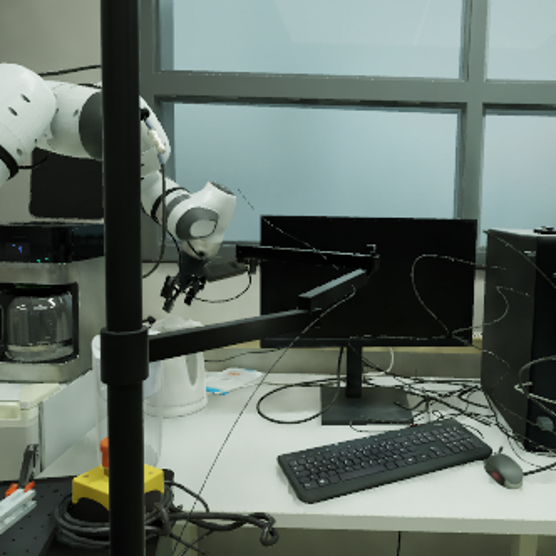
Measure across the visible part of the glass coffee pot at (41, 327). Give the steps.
True size ≈ 16.3 cm
Edge pixels: (22, 288), (22, 361)
Size in the image = 361 - 288 = 73 px
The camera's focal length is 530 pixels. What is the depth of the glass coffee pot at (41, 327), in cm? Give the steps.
Distance = focal length · true size / size in the image = 530 · 16.3 / 73 = 118.3 cm
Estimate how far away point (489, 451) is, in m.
1.167
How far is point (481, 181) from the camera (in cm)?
166.8
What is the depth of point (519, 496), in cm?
101.9
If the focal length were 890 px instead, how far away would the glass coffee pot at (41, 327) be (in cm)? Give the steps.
Distance = focal length · true size / size in the image = 890 · 16.3 / 73 = 198.7 cm
